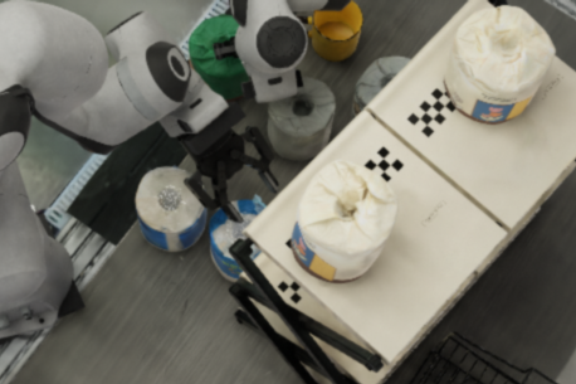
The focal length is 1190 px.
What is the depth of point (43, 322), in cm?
189.3
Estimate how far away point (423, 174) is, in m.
1.538
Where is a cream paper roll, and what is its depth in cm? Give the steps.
Pixel: (501, 56)
Endpoints: (466, 117), (524, 10)
Size in pixels = sqrt((524 - 466)^2 + (117 - 10)^2) = 122 px
True size ≈ 15.5 cm
Depth = focal length * true size / size in pixels = 1190 * 15.5 / 122 = 151.2 cm
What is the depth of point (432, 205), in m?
1.527
